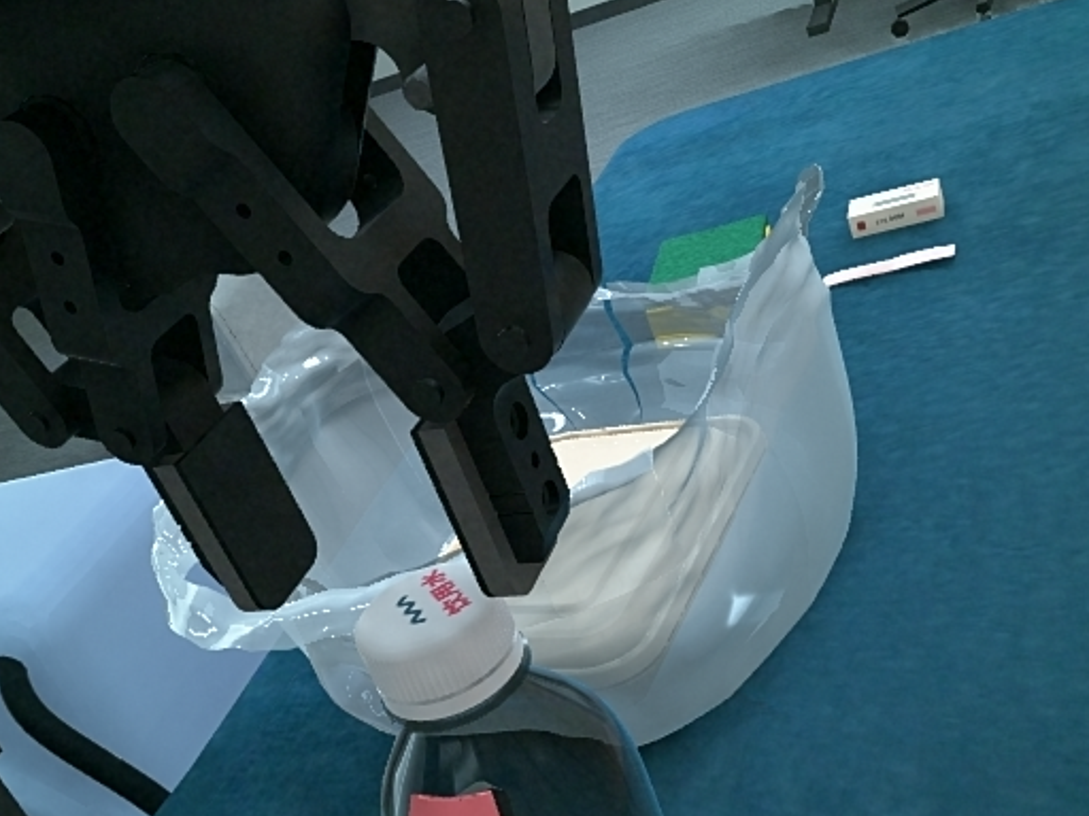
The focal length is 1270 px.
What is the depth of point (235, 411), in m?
0.246
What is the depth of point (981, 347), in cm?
62.7
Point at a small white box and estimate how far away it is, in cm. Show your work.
Position in the image: (913, 202)
Opposite edges: (848, 220), (942, 197)
Apparent size = √((942 - 848)² + (220 - 197)²) = 97 px
True size ≈ 5.7 cm
Depth = focal length · true size / apparent size = 1270 · 5.7 / 97 = 74.6 cm
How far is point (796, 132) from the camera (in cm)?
104.7
